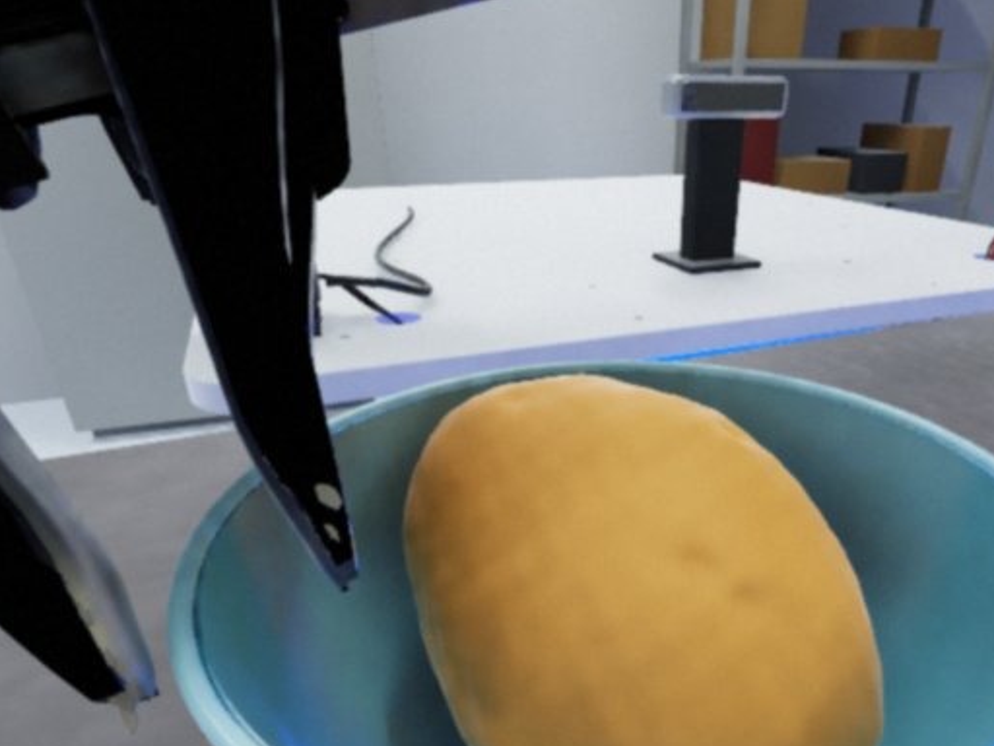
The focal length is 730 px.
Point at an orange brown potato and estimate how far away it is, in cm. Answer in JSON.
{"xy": [622, 715], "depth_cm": 7.8}
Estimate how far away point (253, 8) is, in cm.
8.0
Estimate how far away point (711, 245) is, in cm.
52.7
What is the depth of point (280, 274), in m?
0.080
